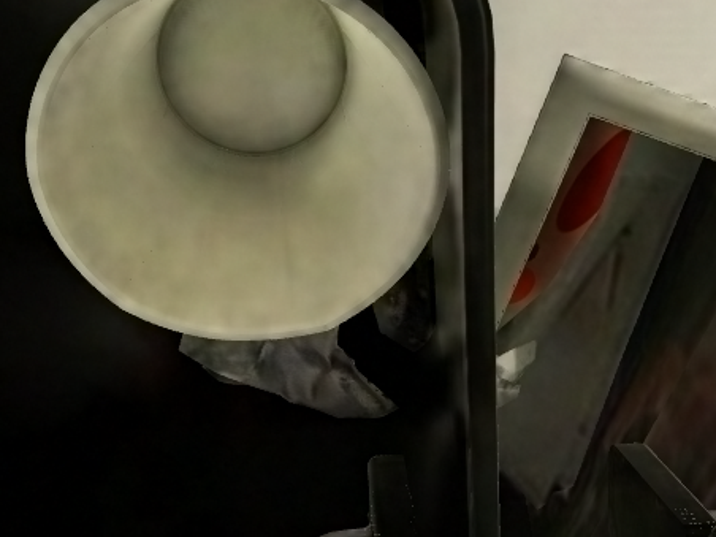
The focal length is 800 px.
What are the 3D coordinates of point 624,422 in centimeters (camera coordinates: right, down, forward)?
(21.2, 12.2, 63.1)

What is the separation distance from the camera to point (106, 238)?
19.3 cm

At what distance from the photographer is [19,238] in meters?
0.21

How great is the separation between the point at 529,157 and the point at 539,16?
5.2 centimetres

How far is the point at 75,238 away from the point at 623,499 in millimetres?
130

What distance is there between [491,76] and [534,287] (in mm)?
387

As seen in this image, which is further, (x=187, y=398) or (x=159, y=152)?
(x=187, y=398)

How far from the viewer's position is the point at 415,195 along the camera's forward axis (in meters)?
0.19

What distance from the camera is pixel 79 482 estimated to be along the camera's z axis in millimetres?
236

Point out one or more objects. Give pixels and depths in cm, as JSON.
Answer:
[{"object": "white cup", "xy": [281, 135], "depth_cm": 27.0}]

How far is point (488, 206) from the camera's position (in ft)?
0.49

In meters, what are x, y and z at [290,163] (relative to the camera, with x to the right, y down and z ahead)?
(-0.022, -0.034, 0.264)

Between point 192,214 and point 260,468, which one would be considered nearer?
point 192,214

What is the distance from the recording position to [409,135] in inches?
7.78

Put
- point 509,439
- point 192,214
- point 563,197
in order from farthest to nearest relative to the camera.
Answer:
point 509,439 > point 563,197 > point 192,214

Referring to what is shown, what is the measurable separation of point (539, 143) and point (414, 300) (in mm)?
79

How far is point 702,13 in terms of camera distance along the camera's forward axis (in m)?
0.29

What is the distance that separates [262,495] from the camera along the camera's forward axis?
0.870ft
